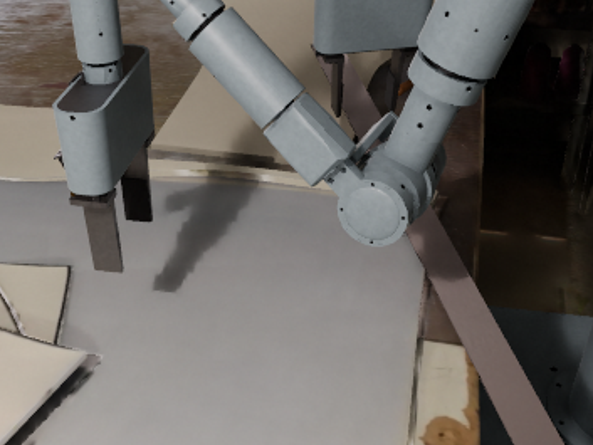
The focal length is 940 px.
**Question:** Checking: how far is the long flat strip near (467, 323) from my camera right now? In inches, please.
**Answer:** Depth: 41.1 in.

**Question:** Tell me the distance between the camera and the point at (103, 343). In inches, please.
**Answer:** 39.2 in.

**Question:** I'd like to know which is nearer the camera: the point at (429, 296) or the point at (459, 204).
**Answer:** The point at (429, 296) is closer to the camera.

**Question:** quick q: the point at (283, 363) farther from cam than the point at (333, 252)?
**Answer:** Nope.

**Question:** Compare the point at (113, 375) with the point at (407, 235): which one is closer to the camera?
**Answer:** Should be the point at (113, 375).

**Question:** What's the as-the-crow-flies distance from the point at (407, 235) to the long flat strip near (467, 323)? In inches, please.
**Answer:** 6.3 in

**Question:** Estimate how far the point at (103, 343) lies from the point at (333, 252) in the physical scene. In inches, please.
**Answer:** Roughly 12.0 in.

